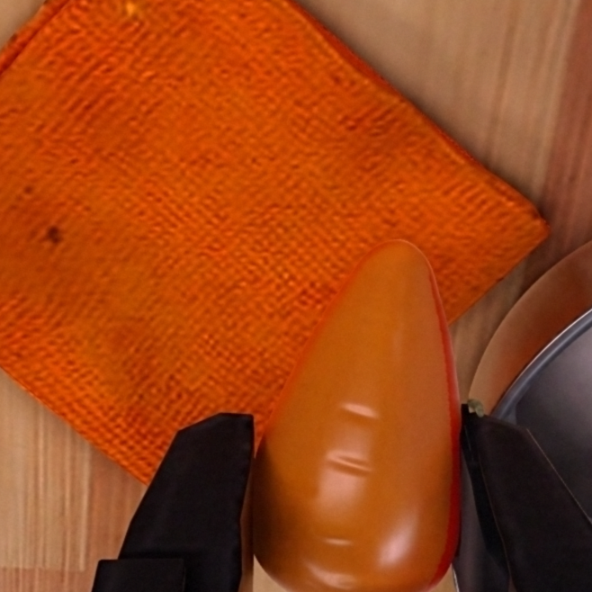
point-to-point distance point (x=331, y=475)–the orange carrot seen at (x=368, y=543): 10 mm
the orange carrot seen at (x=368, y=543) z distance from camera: 147 mm
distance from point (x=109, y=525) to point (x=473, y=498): 133 mm
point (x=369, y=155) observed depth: 206 mm
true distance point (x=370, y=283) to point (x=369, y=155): 60 mm
